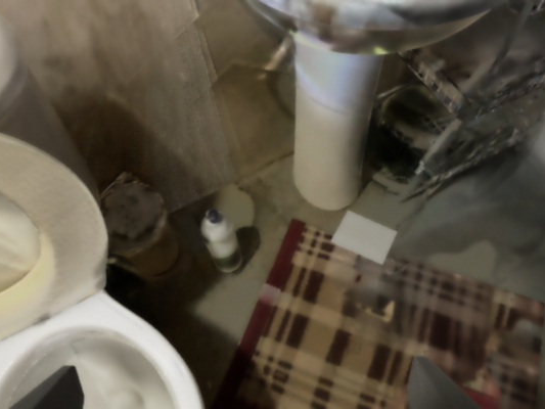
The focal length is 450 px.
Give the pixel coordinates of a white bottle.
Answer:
(220, 253)

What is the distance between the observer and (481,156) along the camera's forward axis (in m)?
1.26

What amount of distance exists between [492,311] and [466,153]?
0.41 meters

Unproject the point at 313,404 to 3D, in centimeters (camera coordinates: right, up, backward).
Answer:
(9.6, -46.8, -105.7)

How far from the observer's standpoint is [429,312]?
1143 mm

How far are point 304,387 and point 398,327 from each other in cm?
27.6

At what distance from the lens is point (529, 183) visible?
1.30m

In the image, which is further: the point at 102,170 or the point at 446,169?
the point at 446,169

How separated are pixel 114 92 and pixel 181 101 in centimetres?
15.2

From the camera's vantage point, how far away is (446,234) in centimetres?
124.3

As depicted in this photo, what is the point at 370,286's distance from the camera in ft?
3.87

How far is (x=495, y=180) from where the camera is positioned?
1.31 metres

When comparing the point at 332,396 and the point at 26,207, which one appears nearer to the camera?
the point at 26,207

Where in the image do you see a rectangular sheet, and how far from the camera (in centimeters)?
(379, 242), 123.6 centimeters

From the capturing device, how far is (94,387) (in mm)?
909

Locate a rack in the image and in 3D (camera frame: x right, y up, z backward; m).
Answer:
(525, 7), at (0.395, 0.308, -0.706)

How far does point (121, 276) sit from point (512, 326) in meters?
1.02

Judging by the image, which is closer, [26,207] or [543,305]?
[26,207]

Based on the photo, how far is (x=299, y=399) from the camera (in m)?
1.06

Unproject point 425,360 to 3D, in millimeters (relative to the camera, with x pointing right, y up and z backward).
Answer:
(39, -39, -113)

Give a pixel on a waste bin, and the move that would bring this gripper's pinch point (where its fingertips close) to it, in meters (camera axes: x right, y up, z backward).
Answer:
[151,245], offset (-0.269, -0.049, -0.912)
